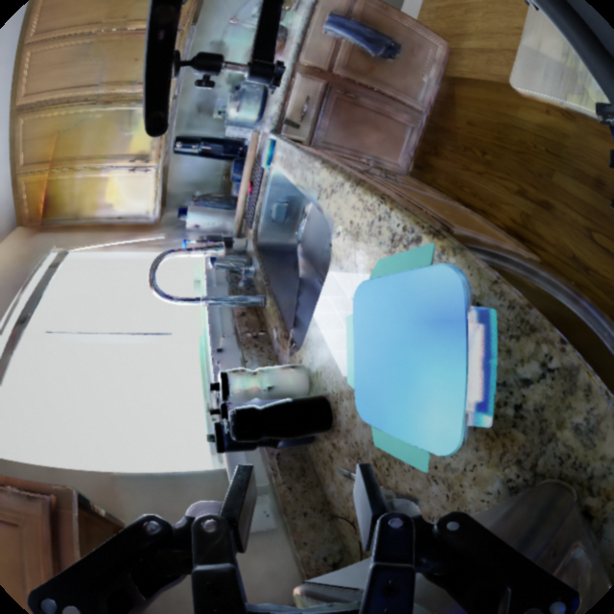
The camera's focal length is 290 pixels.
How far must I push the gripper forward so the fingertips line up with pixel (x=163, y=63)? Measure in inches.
2.9 inches from the fingertips.
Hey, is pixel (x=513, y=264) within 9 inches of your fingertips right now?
no
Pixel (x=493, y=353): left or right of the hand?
Confirmed: right.
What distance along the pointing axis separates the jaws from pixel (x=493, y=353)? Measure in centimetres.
Roughly 6.5 centimetres ahead of the tips.
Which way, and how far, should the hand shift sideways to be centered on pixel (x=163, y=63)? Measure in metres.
0.132 metres left.
